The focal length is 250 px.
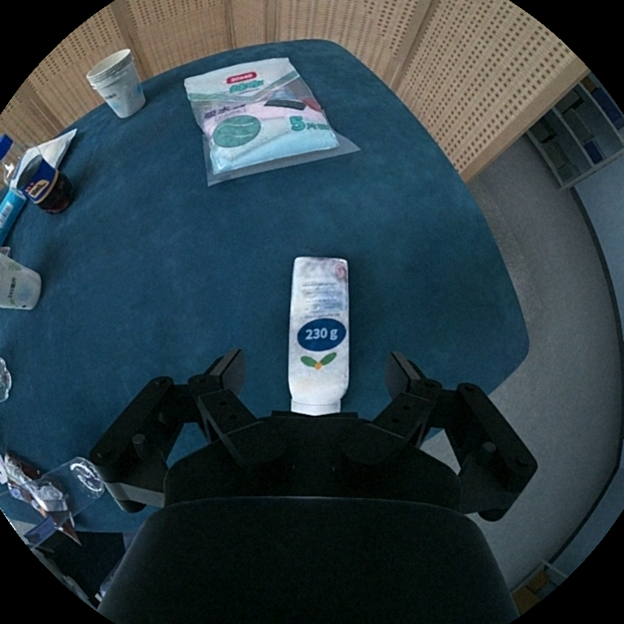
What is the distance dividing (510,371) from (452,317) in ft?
0.41

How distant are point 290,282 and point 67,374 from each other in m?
0.29

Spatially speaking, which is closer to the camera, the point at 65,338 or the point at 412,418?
the point at 412,418

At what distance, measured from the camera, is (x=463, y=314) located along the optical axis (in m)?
0.25

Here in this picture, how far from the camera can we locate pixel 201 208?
0.24 m

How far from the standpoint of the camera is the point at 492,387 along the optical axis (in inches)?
9.68

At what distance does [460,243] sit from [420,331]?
12.6cm

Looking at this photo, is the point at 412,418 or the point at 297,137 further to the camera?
the point at 297,137

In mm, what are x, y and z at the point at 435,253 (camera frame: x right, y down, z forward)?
(139, -65, 258)

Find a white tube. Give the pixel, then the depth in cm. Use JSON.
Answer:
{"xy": [319, 370], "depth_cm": 18.5}

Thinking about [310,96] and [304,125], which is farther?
[310,96]

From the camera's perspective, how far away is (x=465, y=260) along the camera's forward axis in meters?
0.26

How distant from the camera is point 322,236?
247 millimetres

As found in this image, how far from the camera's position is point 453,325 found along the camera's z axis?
250 mm

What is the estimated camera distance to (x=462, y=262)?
0.26 metres

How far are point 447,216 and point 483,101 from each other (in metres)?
0.48

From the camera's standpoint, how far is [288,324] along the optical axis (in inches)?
9.15

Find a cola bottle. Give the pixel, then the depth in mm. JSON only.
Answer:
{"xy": [54, 189], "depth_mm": 182}

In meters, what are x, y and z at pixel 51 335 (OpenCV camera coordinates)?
(-0.329, 0.030, 0.199)
